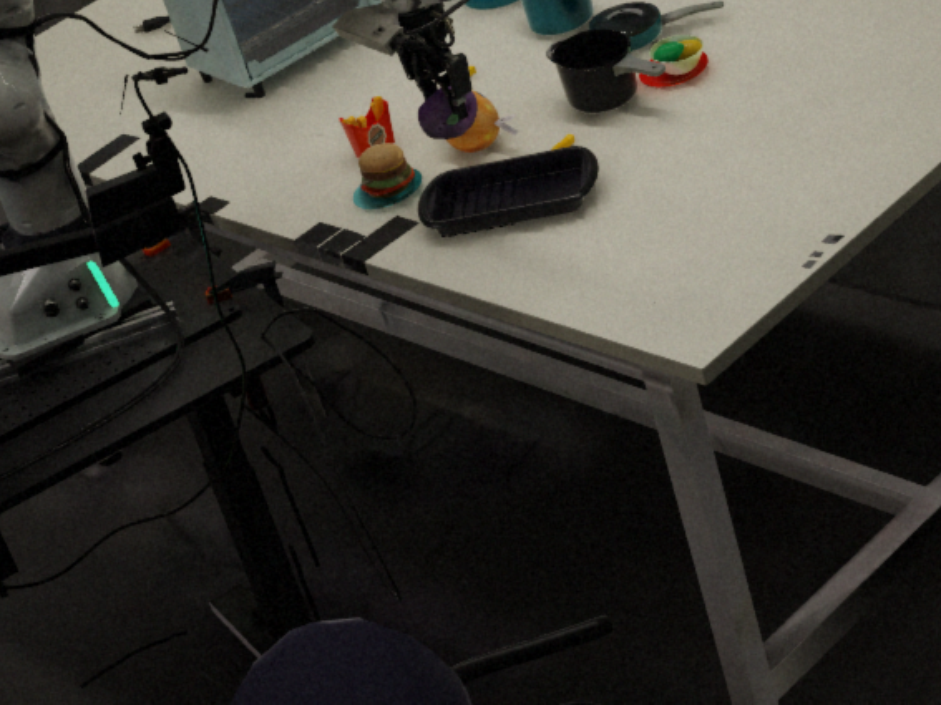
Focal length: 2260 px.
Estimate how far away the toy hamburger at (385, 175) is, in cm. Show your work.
Real size ≈ 7.6 cm
Edge pixels: (371, 147), (395, 195)
Size in the image = √((395 - 371)² + (195 - 147)²) = 54 px
Distance = focal length × real size / size in the image = 2260 × 7.6 / 54 = 318.1 cm
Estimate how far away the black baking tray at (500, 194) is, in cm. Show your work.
Real size ≈ 25.4 cm
Edge pixels: (418, 209), (597, 174)
Size in the image = √((597 - 418)² + (209 - 174)²) = 182 px
Distance = focal length × real size / size in the image = 2260 × 25.4 / 182 = 315.4 cm
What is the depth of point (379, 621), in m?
3.72
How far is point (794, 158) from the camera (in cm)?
306.6
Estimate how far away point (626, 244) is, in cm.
298.2
